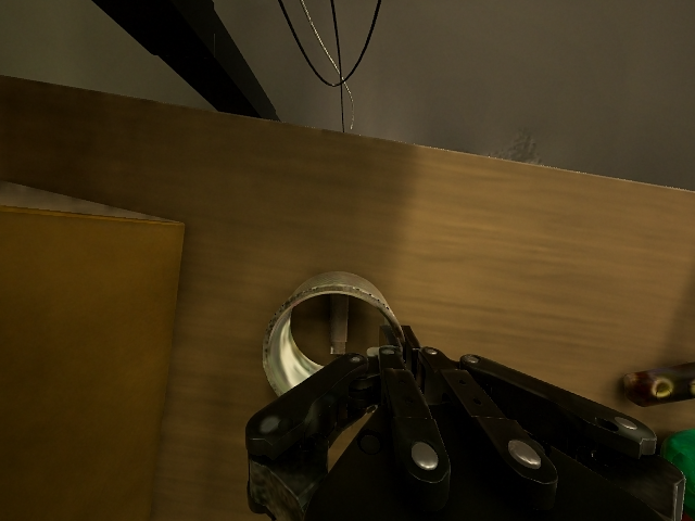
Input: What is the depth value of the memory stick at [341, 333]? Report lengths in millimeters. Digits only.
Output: 190
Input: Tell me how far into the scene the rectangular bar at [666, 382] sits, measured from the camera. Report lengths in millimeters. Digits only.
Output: 184
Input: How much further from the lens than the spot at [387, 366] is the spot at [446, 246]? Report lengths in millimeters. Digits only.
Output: 87
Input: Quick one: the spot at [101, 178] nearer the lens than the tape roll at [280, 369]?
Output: No
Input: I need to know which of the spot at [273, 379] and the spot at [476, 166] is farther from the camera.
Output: spot at [476, 166]
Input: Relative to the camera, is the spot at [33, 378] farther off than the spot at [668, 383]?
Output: No
